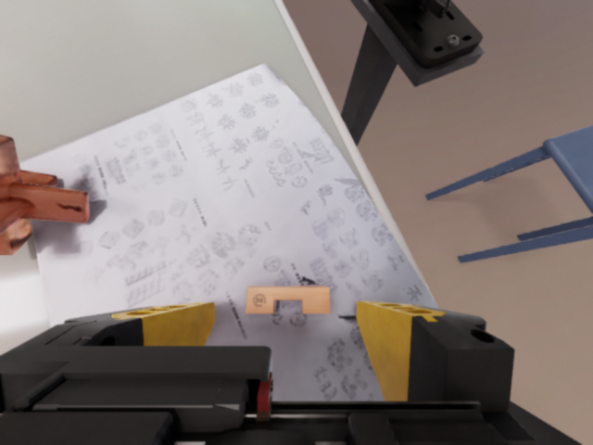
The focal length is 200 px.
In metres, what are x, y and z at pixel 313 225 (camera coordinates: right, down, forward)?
(0.015, 0.003, 0.175)

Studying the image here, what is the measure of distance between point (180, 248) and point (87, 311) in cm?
8.4

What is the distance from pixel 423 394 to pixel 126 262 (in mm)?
215

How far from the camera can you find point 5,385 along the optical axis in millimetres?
50

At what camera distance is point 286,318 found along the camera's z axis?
157mm

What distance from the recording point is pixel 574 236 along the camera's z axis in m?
0.529

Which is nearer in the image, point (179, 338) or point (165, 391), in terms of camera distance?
point (165, 391)

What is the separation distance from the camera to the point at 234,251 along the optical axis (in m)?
0.170

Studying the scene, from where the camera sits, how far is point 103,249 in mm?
169

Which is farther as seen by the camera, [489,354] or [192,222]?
[192,222]

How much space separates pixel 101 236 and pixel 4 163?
0.233 feet

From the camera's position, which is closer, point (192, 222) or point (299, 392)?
point (299, 392)

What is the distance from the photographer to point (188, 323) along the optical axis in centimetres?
10.2

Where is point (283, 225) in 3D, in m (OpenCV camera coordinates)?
(-0.011, 0.003, 0.175)

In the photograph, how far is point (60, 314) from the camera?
157mm

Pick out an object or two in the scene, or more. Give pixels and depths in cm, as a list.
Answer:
- stool [574,167]: 49.4 cm

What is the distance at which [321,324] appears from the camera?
0.513ft

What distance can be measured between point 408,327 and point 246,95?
0.788 feet
